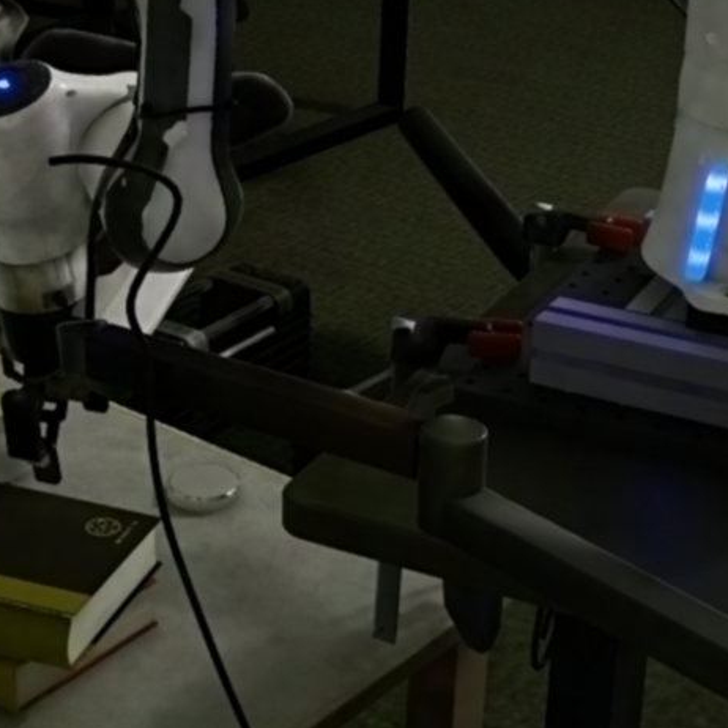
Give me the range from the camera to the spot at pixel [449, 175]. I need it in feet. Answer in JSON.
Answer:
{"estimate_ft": 9.5}
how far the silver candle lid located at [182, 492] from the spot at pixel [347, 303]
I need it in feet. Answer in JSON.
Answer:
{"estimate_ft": 5.0}
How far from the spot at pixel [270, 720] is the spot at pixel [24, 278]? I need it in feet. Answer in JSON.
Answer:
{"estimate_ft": 1.2}
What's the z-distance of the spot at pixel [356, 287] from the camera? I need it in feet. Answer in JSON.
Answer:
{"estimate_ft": 10.8}
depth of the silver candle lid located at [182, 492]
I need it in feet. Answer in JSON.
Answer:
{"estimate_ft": 5.6}
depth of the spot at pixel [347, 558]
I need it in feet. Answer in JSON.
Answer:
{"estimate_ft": 5.4}
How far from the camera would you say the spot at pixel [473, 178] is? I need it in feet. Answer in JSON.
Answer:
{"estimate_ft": 9.4}
